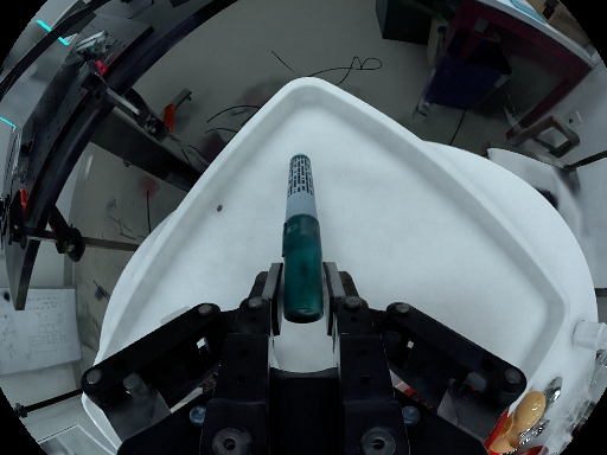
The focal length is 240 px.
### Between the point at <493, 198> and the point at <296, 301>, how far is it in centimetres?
25.8

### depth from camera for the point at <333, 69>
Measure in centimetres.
108.1

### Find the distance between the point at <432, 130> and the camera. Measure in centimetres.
96.8

